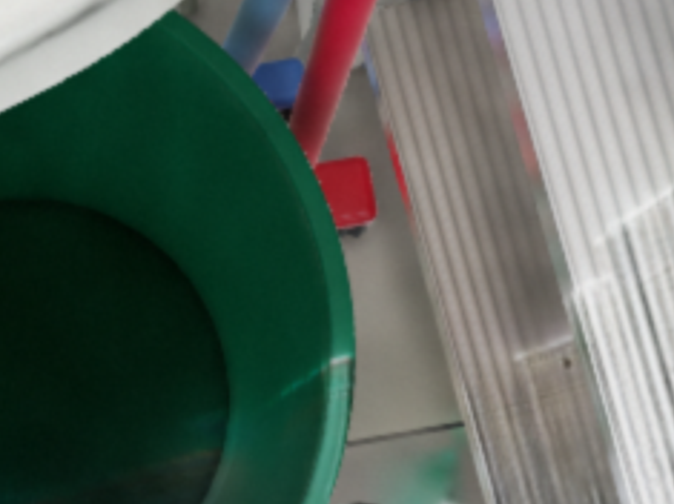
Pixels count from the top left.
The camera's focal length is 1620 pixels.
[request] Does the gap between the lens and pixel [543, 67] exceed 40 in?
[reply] no
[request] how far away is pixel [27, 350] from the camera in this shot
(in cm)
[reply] Somewhere near 108.0 cm.
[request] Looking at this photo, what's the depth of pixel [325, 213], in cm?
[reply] About 75.2 cm from the camera.
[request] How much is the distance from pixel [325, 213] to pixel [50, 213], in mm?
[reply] That's roughly 393 mm.
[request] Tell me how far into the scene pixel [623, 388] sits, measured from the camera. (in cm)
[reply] About 68.3 cm.
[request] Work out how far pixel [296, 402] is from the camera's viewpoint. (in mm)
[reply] Around 821 mm.
